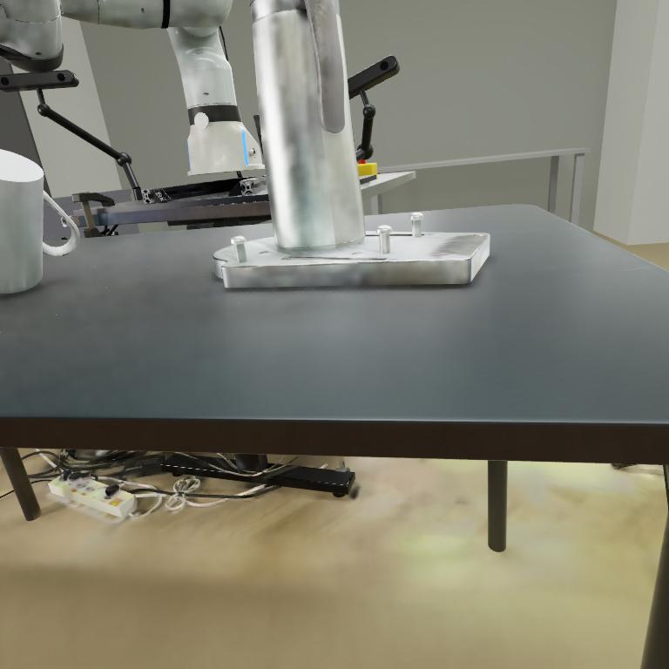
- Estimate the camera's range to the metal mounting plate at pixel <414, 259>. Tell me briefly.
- Depth: 36.3 centimeters.
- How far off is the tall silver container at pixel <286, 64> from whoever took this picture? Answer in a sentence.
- The depth is 38.1 centimeters.
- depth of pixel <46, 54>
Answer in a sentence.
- Pixel <46, 54> sits about 82.3 centimeters away.
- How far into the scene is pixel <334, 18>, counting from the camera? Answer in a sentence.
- Its depth is about 34.3 centimeters.
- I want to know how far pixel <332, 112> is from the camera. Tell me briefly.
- Roughly 35.9 centimeters from the viewpoint.
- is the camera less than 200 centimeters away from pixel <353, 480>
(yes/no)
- yes
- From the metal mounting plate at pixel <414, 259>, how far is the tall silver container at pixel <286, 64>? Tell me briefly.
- roughly 19.6 centimeters
